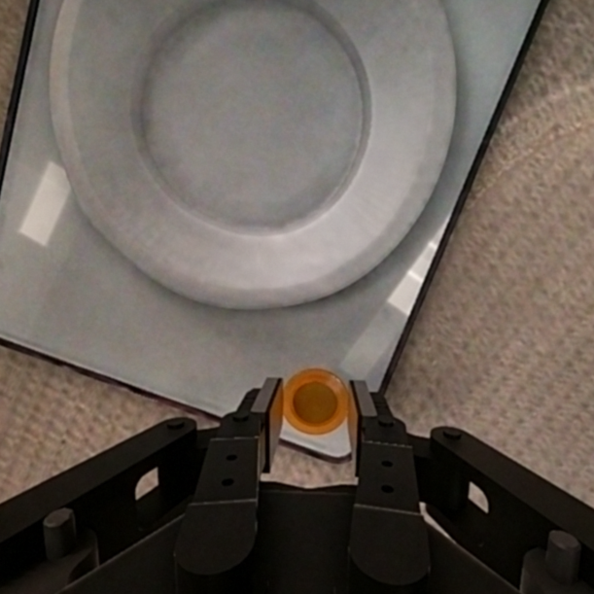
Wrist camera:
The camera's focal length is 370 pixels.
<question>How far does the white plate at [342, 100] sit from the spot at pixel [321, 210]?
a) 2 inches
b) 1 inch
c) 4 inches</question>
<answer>a</answer>
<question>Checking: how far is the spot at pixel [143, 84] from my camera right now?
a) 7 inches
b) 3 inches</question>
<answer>a</answer>
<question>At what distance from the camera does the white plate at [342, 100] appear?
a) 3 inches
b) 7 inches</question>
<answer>b</answer>
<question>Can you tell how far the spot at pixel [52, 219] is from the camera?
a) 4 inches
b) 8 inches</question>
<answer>b</answer>
